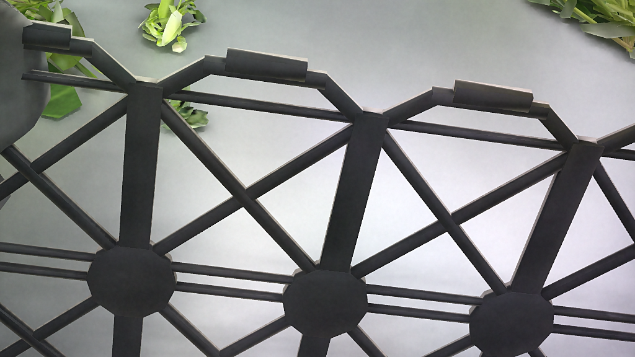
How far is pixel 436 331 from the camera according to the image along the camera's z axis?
311 mm

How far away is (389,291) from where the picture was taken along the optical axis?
225mm

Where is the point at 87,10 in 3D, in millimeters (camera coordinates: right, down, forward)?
(-94, -69, 414)

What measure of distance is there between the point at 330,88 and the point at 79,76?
0.047 metres

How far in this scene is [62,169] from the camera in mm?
339

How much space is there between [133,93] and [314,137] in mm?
189

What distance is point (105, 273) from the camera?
8.64 inches

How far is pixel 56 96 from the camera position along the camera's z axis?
14.39 inches

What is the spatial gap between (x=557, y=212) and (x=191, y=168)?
169 millimetres

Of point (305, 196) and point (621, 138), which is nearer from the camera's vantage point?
point (621, 138)

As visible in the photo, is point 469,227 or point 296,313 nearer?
point 296,313

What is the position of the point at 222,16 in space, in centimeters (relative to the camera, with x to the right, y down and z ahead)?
(-4.0, -6.9, 42.8)

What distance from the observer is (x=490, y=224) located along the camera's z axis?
35.5 centimetres

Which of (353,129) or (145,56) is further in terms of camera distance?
(145,56)

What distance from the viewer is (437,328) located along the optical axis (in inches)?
12.31

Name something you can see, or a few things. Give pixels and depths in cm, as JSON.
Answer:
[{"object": "black plastic lattice divider", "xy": [331, 301], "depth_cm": 22.6}]

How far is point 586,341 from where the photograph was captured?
0.319 meters
